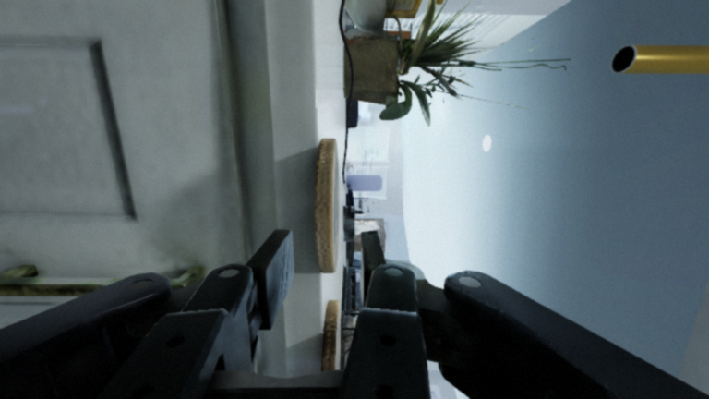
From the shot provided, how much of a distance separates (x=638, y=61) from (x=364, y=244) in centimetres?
89.8

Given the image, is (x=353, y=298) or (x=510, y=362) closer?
(x=510, y=362)

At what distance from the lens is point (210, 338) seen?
4.4cm

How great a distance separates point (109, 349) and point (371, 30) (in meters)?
0.823

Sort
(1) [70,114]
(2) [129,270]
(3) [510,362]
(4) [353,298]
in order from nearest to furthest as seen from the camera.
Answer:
(3) [510,362] < (1) [70,114] < (2) [129,270] < (4) [353,298]

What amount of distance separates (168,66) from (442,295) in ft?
0.699

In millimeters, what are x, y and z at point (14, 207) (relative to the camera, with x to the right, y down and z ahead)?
(-261, 6, 205)

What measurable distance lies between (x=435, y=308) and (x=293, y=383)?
0.126 ft

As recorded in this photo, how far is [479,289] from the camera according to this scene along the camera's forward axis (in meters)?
0.063

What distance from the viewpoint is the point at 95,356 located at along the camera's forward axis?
0.062 m

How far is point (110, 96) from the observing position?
0.604 ft

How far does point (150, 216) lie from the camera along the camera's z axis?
20.4 centimetres

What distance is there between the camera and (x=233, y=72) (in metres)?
0.193

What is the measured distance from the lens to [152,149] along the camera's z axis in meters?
0.191

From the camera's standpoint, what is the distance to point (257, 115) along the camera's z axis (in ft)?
0.681

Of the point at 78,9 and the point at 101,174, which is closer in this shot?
the point at 78,9

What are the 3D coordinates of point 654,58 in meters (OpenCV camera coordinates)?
(0.691, -0.324, 0.616)
